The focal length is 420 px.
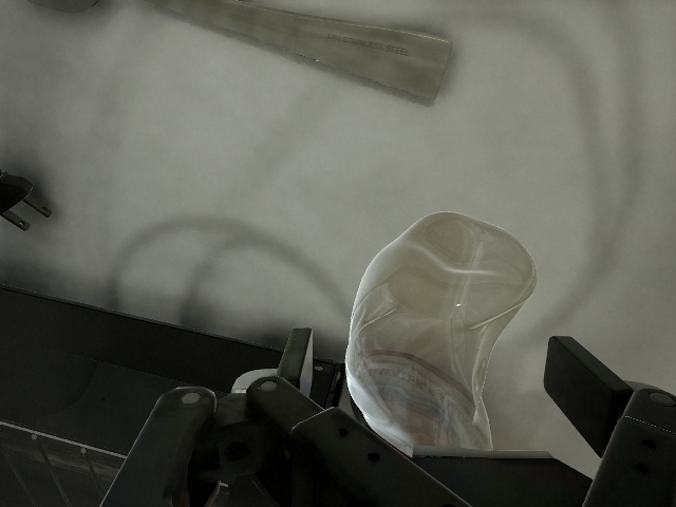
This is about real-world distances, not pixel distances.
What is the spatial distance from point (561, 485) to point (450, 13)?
14.1 centimetres

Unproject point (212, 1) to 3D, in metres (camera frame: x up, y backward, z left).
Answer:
(0.092, -0.153, 0.046)

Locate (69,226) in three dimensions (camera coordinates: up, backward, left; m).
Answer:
(0.015, -0.232, 0.148)

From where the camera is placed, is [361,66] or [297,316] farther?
[297,316]

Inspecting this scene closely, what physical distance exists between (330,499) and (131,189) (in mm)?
178

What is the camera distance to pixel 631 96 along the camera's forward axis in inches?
5.72

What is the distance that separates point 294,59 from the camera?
0.530ft

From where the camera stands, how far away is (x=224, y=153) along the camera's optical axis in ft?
0.620

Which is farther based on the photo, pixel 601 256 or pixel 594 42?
pixel 601 256

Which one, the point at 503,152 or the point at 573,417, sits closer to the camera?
the point at 573,417

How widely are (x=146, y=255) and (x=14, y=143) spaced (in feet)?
0.269

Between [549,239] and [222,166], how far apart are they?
147 millimetres

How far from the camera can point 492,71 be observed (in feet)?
0.492

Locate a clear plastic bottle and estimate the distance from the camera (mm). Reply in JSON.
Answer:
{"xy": [411, 290], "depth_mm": 142}

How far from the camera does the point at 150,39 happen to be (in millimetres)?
169

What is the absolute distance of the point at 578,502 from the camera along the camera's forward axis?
0.078 m

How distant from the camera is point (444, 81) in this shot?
155 millimetres

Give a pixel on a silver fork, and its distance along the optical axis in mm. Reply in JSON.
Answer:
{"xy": [338, 42], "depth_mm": 151}

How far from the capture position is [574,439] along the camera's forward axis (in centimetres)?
23.8
